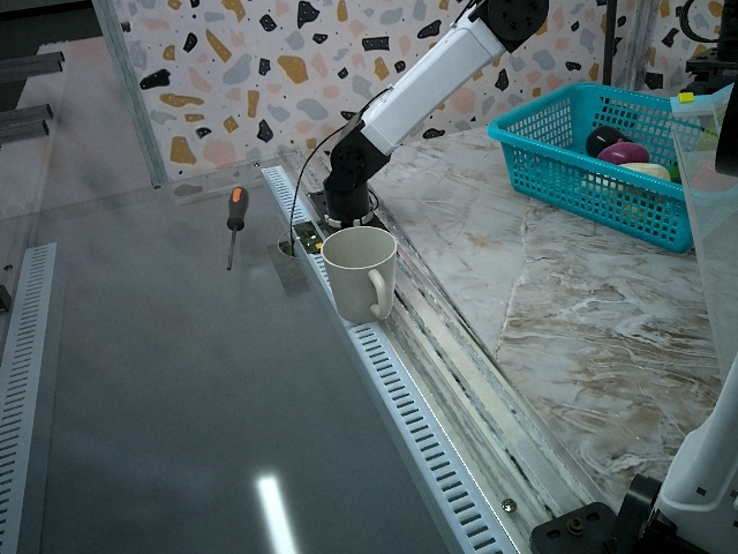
I want the one farther from the camera, the spot at pixel x=524, y=21 or the dark grey microphone stand at x=607, y=72.
A) the spot at pixel x=524, y=21
B) the dark grey microphone stand at x=607, y=72
B) the dark grey microphone stand at x=607, y=72
I want the one farther from the camera, the spot at pixel x=563, y=261 or the grey mug at x=366, y=292.
A) the spot at pixel x=563, y=261
B) the grey mug at x=366, y=292
A) the spot at pixel x=563, y=261
I want the one farther from the camera, the teal plastic basket at x=683, y=242 or the spot at pixel x=599, y=80.
A) the teal plastic basket at x=683, y=242
B) the spot at pixel x=599, y=80
B) the spot at pixel x=599, y=80
